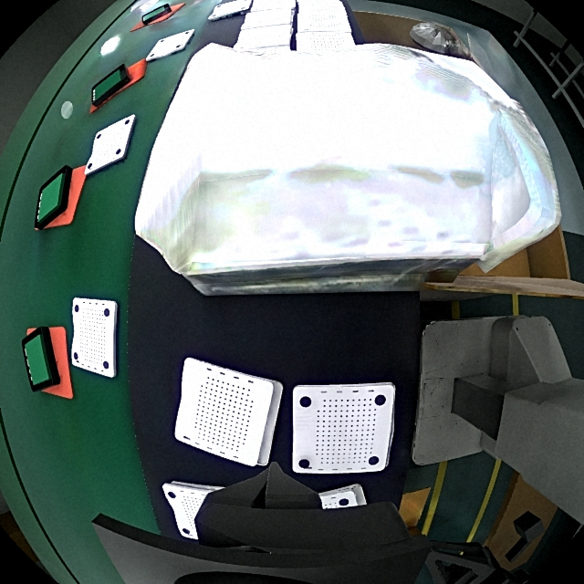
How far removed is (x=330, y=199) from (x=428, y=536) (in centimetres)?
167.7

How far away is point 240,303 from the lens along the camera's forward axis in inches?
10.57

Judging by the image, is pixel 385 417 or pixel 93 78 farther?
pixel 93 78

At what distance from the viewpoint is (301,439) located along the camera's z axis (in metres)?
0.236

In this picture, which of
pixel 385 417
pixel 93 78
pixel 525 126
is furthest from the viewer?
pixel 93 78

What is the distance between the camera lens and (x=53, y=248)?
32.5 centimetres

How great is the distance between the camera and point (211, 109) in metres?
0.165

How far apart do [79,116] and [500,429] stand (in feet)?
4.086

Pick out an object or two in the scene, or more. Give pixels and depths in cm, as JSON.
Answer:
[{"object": "black rectangular box", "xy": [112, 78], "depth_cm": 34.8}, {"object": "white tv box cover", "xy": [191, 387], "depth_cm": 25.3}, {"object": "white plate", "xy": [304, 438], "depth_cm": 23.6}]

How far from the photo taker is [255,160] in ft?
0.632

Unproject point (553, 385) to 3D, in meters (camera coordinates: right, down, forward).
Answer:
(0.611, 0.219, 0.348)

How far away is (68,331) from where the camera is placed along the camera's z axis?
0.302m

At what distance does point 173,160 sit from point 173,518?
447 millimetres

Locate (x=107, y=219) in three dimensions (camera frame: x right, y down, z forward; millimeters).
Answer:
(-284, -112, 314)

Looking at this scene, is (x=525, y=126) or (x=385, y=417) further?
(x=385, y=417)

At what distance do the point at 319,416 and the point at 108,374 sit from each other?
11.14 inches

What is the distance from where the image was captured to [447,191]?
186mm

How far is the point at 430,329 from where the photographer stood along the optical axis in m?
0.705
